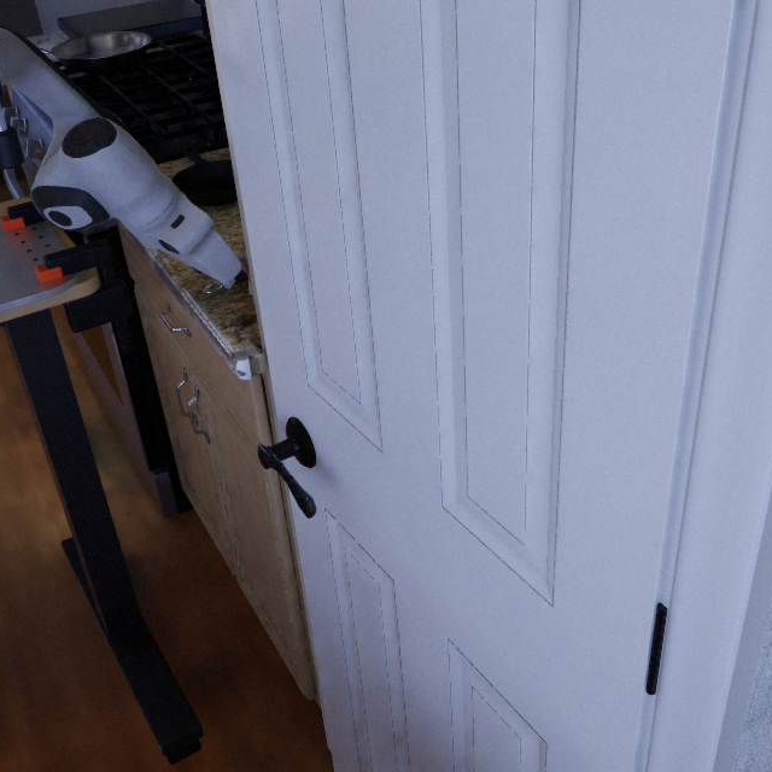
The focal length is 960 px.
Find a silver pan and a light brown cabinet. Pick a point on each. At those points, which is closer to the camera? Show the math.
Silver pan: at (83, 57), depth ≈ 241.0 cm
Light brown cabinet: at (249, 502), depth ≈ 167.1 cm
Comparison: 167.1 < 241.0
Closer to the camera: light brown cabinet
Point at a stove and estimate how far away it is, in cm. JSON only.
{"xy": [97, 81], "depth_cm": 231.3}
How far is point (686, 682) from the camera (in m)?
0.663
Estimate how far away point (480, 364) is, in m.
0.745
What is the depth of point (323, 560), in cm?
125.2
